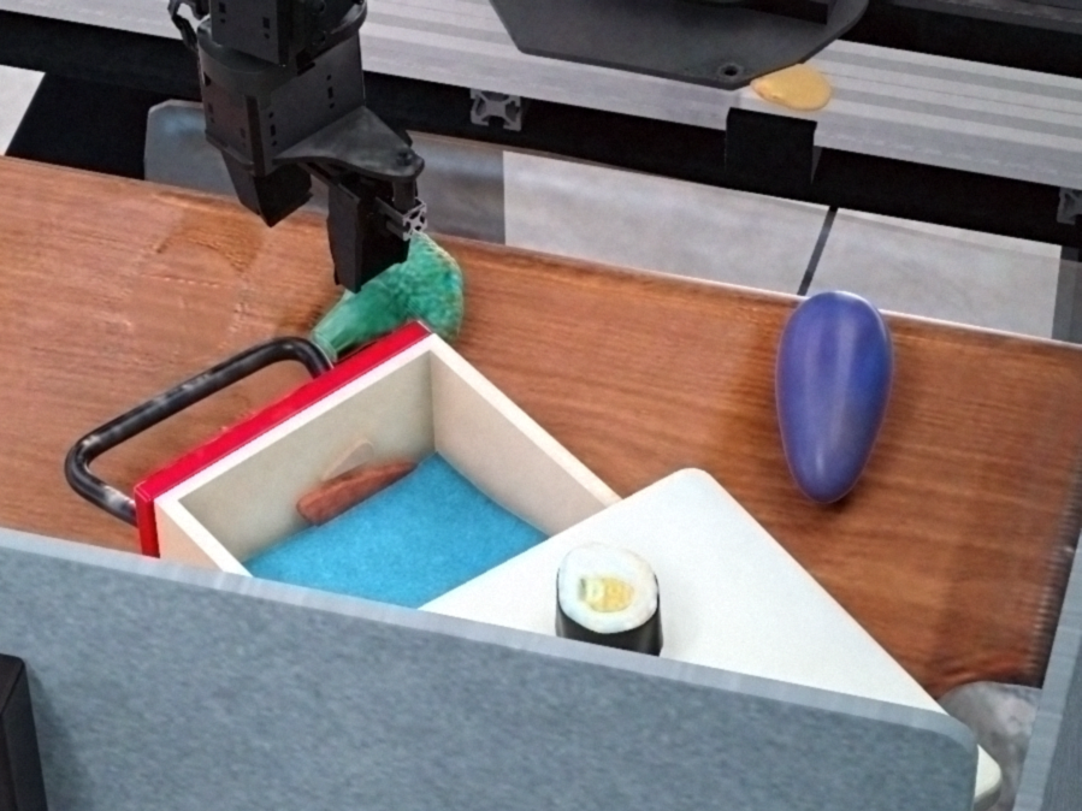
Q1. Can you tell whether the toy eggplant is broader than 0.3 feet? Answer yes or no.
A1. no

